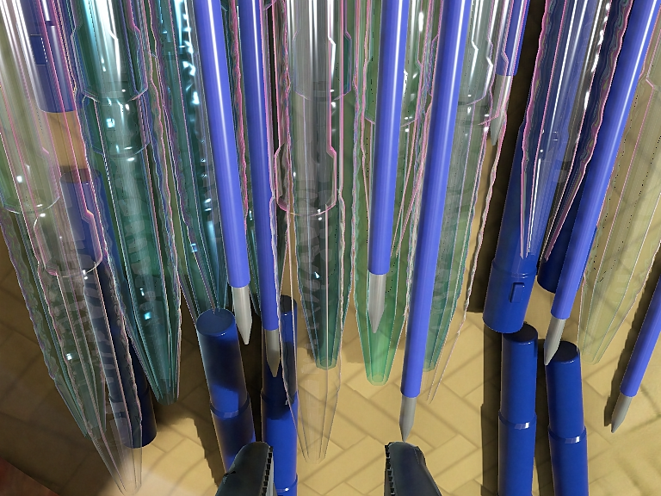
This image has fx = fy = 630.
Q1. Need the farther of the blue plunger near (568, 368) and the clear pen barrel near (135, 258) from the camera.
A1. The blue plunger.

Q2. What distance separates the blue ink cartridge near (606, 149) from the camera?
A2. Maybe 9.1cm.

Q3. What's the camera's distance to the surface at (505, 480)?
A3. Roughly 13.1cm from the viewpoint.

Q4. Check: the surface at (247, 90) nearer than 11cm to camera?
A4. yep

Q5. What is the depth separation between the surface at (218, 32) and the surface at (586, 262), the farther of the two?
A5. Around 3.3cm, I think.

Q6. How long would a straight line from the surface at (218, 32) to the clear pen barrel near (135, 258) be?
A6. roughly 3.5cm

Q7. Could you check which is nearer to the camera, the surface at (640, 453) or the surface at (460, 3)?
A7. the surface at (460, 3)

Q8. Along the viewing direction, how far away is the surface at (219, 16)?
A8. The surface at (219, 16) sits about 7.1cm away.

